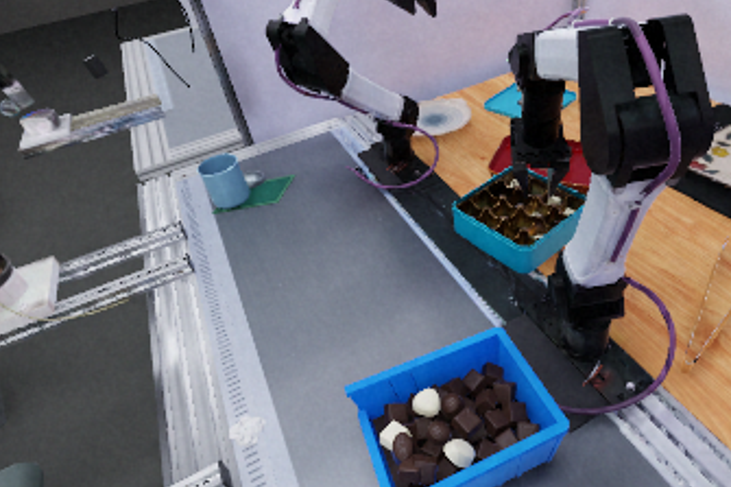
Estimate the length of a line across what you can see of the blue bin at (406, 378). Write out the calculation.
Actual span ≈ 21.0 cm
Opposite edges: (371, 460), (545, 390)
Span in the image = sqrt((545 - 371)^2 + (460 - 390)^2) = 188 px
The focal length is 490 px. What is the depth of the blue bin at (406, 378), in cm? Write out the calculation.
Depth = focal length * actual span / span in the image = 490 * 21.0 / 188 = 54.7 cm
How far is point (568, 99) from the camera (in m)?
1.286
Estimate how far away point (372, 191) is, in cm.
106.0
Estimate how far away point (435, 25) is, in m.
1.341
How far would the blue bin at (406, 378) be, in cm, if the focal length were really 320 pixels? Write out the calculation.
Depth = focal length * actual span / span in the image = 320 * 21.0 / 188 = 35.7 cm
